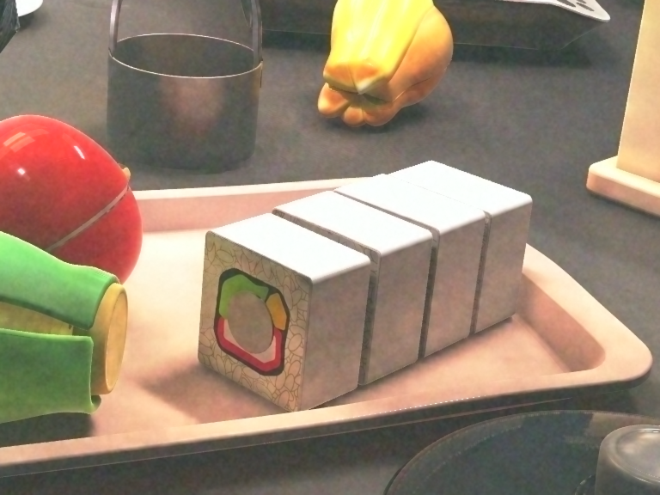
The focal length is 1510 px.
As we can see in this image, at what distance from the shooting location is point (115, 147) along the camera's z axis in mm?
533

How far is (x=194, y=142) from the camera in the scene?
0.522 meters

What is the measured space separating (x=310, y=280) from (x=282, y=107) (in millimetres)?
261

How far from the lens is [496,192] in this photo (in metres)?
0.419

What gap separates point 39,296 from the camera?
0.332m

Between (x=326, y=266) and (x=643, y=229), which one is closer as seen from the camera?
(x=326, y=266)

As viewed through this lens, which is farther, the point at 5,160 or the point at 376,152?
the point at 376,152

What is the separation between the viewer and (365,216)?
0.392 m

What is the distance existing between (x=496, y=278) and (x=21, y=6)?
13.36 inches

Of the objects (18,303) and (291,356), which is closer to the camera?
(18,303)

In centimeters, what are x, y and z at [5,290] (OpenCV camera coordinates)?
(-7.1, 0.9, 33.0)

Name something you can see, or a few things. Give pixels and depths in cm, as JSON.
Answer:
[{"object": "yellow toy food", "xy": [329, 97], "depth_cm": 58.5}]

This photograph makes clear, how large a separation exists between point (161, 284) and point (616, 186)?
0.606 ft

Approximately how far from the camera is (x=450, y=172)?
431 millimetres

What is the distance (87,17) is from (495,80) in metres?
0.194

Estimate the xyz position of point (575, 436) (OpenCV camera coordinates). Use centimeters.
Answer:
(5.6, 4.3, 34.6)

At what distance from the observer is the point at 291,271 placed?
35.8cm

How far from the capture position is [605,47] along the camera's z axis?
2.452 ft
